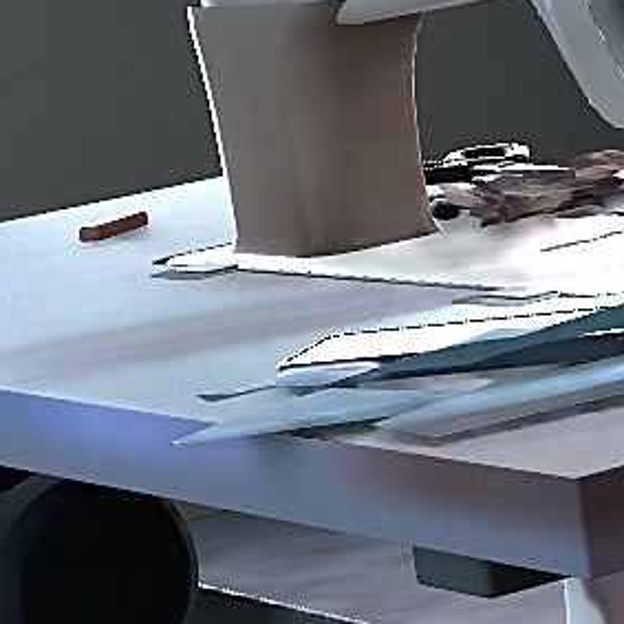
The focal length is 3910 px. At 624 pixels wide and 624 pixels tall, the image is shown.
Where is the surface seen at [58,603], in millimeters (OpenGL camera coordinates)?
(-136, -156, -2099)

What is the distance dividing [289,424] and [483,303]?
1.005ft

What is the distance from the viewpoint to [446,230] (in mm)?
2190

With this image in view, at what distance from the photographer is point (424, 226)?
2.183 m

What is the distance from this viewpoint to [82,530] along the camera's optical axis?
2.104 meters

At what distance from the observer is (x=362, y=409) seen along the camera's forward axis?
63.29 inches

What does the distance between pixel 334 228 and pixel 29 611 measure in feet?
0.894

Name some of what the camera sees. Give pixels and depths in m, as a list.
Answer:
- pale cloth (552, 386): 1.568 m

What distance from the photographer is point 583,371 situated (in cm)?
158.6

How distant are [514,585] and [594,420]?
78mm

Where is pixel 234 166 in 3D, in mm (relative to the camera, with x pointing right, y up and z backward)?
(-44, 83, -2224)

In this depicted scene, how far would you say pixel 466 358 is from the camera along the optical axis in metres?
1.616

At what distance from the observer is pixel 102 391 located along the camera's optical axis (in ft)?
5.879

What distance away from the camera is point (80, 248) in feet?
7.828
